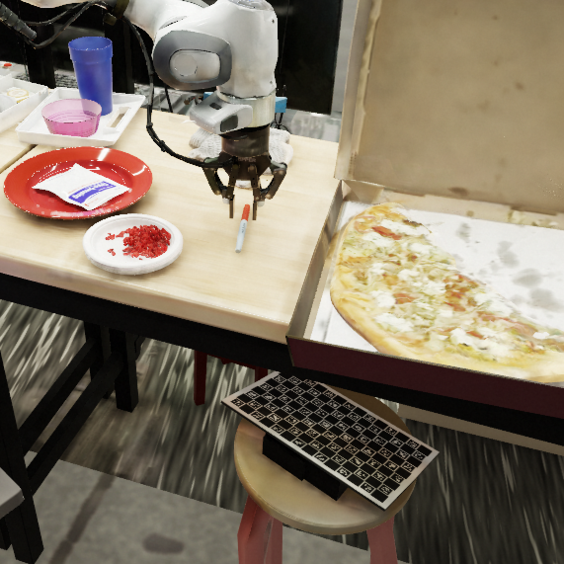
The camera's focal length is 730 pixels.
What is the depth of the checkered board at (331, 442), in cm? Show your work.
Actual size ≈ 32.1 cm
Opposite edges: (241, 389), (406, 487)
Size in pixels = √((406 − 241)² + (487 − 389)²) = 192 px
Distance from the camera = focal length × actual size ÷ size in pixels = 730 × 32.1 ÷ 192 = 122.0 cm
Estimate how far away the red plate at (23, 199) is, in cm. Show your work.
Actual size ≈ 25.8 cm
Opposite edges: (3, 182), (151, 182)
Size in pixels = 151 − 3 = 148 px
Distance from the camera = focal length × actual size ÷ size in pixels = 730 × 25.8 ÷ 148 = 127.3 cm
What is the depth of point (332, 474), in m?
1.132
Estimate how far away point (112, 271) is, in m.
1.107
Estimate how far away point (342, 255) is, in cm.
115.6
